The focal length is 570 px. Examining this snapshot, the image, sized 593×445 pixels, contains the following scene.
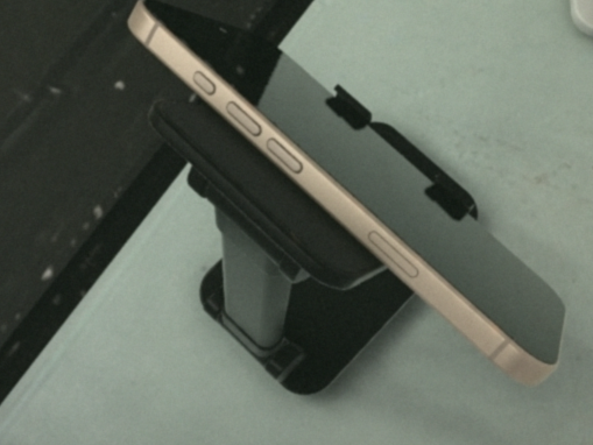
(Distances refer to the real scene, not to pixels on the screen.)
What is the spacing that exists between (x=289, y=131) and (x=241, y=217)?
0.99 inches

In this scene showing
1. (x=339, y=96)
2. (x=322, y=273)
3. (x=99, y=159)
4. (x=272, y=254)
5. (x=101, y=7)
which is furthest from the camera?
(x=101, y=7)

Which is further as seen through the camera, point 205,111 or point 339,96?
point 339,96

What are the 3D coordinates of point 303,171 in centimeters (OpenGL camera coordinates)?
(0.2, 1.2, -14.4)

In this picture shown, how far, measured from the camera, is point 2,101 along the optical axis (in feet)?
0.959

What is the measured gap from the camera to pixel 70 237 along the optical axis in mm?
268

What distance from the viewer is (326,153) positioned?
0.506 feet

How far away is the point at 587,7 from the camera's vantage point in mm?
263

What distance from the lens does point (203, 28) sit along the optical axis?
0.179 m

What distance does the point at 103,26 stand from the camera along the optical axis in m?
0.297

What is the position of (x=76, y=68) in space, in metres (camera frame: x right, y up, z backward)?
(-0.097, 0.070, -0.293)

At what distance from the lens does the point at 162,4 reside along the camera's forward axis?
174 millimetres

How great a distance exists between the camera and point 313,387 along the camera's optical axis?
232 millimetres

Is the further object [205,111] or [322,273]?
[205,111]

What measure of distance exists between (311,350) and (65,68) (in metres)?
0.174

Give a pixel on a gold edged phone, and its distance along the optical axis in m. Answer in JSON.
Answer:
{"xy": [275, 121], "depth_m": 0.150}

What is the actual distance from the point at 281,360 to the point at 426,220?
90mm

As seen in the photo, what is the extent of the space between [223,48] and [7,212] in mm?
150
